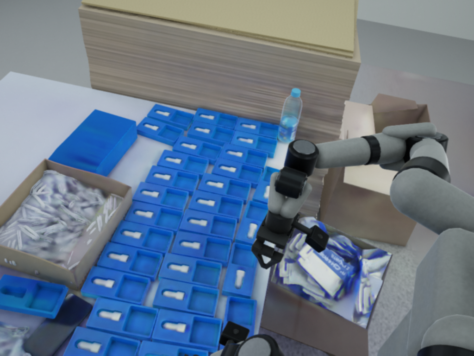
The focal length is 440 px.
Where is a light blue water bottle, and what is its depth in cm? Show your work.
Location: (293, 110)
Edges: (280, 117), (299, 121)
Apparent size = √((299 − 280)² + (121 − 117)²) = 19 px
True size ≈ 6.7 cm
Distance = focal length × true size ÷ apparent size = 440 × 6.7 ÷ 19 = 155.2 cm
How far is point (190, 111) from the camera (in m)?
1.726
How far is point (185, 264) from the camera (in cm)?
121.9
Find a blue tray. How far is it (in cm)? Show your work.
Location: (168, 195)
Edges: (135, 191), (187, 200)
Apparent size = √((187 − 135)² + (200 − 191)²) = 53 px
True size ≈ 16.5 cm
Distance = focal length × true size ÷ apparent size = 440 × 16.5 ÷ 53 = 137.0 cm
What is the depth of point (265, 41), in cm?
150.0
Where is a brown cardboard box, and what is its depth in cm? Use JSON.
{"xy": [42, 264], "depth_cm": 111.5}
